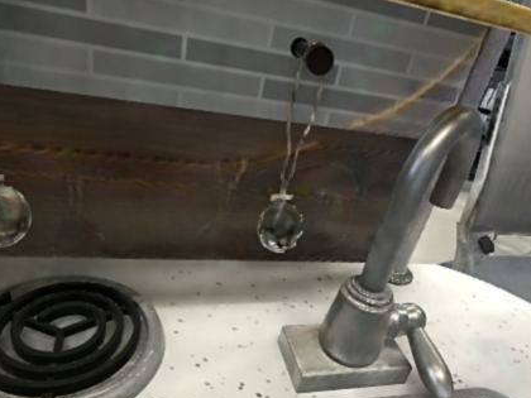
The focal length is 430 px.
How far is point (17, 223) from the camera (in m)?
0.28
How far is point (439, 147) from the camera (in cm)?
24.0
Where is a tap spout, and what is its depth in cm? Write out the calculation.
Position in the image: (463, 139)
Endpoints: (374, 292), (468, 105)
Size in the image = sqrt((468 - 374)^2 + (292 - 105)^2) = 209 px
True size ≈ 12.6 cm
Distance from the camera = focal length * true size / size in the image = 430 * 12.6 / 209 = 25.9 cm
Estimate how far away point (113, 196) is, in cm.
35.2
